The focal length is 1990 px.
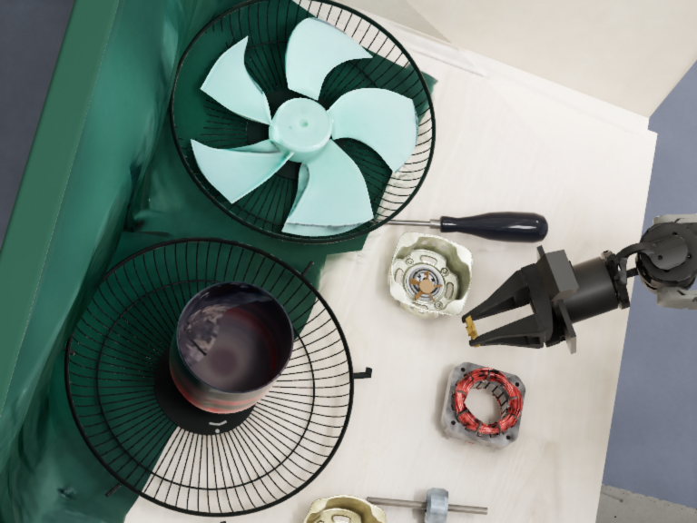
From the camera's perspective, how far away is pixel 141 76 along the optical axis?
174.7 centimetres

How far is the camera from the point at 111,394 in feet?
6.655

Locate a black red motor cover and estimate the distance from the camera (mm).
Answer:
(245, 360), 2021 mm

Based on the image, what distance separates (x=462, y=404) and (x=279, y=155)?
33.2 centimetres

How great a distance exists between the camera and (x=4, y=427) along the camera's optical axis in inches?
64.32

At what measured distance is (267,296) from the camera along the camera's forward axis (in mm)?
1976

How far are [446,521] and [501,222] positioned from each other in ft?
1.127

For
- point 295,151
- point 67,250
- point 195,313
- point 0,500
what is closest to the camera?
point 67,250

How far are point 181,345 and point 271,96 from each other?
13.22 inches

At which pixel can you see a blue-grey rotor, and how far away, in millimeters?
(435, 509), 2026 millimeters

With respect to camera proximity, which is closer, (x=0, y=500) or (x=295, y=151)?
(x=0, y=500)

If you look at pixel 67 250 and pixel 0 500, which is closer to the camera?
pixel 67 250

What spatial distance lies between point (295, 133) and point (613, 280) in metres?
0.381

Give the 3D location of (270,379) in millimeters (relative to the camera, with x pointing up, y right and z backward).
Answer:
(-119, -78, -2013)

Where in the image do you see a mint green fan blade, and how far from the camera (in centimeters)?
[336, 182], 214.4 centimeters

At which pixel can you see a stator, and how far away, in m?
(459, 422), 2.075 m

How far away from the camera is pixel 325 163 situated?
2153 millimetres

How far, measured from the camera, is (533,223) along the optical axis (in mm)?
2176

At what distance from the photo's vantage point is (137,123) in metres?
1.742

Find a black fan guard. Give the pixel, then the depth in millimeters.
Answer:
[188, 411], 2041 millimeters

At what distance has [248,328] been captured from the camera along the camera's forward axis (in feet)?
6.676

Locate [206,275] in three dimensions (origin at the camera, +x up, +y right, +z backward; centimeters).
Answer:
(-1.5, -14.9, -209.9)
